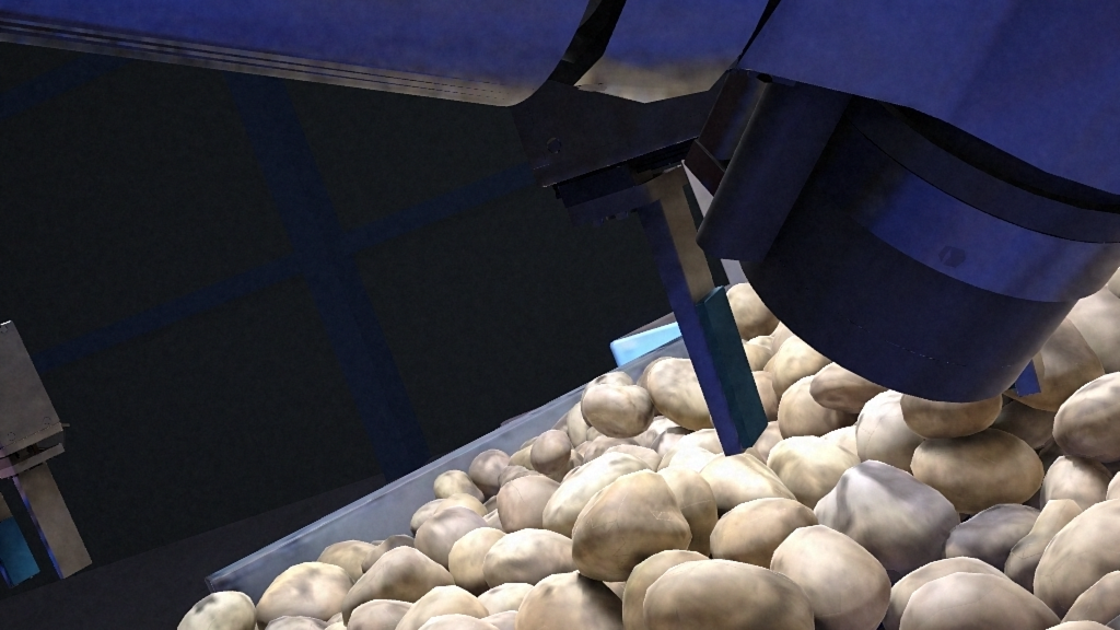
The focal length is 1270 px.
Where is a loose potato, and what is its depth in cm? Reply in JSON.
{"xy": [602, 551], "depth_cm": 49.2}
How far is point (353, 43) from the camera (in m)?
0.15
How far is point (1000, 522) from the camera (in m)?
0.49
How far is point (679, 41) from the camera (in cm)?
16.5
